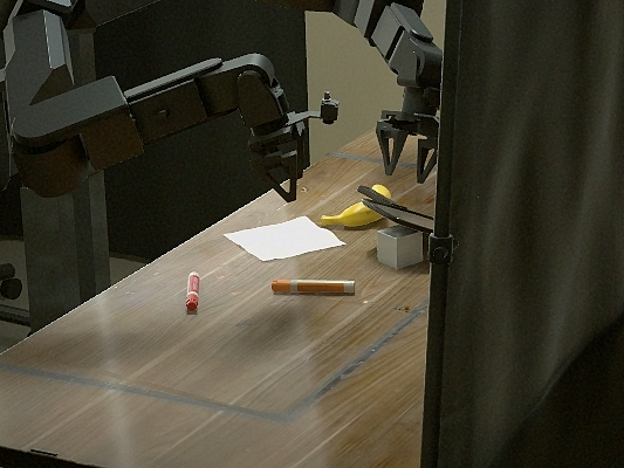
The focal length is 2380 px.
From the camera, how far is the small white cube block seen at 404,249? Answer: Roughly 3.67 m.
From the camera, how far is the white sheet seen at 310,239? Answer: Roughly 3.81 m.
From the camera, how far is the black hand mirror seen at 379,200? Answer: Roughly 3.83 m.
From the camera, how far is the yellow banana seen at 352,219? Answer: Roughly 3.84 m.
